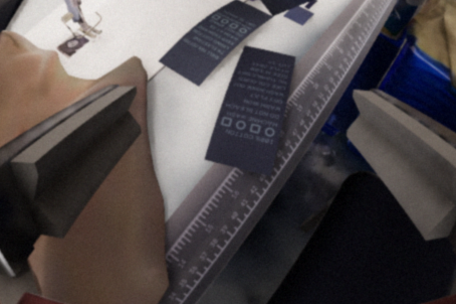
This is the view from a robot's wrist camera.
### how do i move the hand so it points straight at pixel x=51, y=73, left/right and up/down
Answer in inches. Round it.
The offset is 6 inches left and 0 inches up.

### How much should the claw move across and up or down to aim at pixel x=350, y=235? Answer in inches. Round it.
Just 7 inches right and 11 inches down.

### displacement to the dark rectangular label at x=251, y=103, fingertip origin, gripper axes
Answer in inches. Round it.
0 inches right, 1 inch down and 2 inches forward in the hand's frame.

### What's the depth of pixel x=350, y=235 in this frame? Answer in inches. Round it.
I'd say 17 inches.

